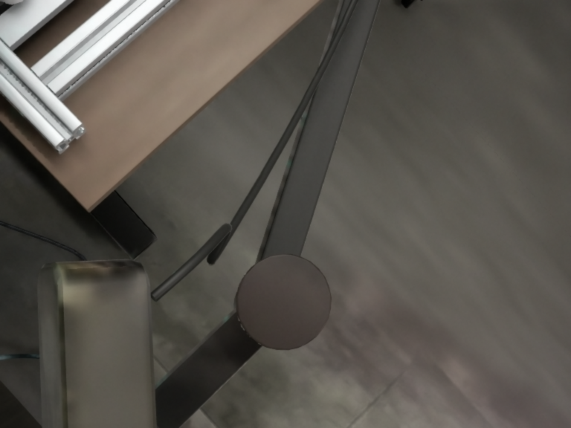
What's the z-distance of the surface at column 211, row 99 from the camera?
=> 84.3 cm
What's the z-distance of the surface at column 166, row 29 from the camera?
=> 83.7 cm
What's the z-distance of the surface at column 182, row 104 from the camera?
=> 82.9 cm
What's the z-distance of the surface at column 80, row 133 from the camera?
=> 79.8 cm
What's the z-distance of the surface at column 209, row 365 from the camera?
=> 36.1 cm
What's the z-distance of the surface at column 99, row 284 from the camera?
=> 25.2 cm
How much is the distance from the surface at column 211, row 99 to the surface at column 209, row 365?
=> 52.5 cm
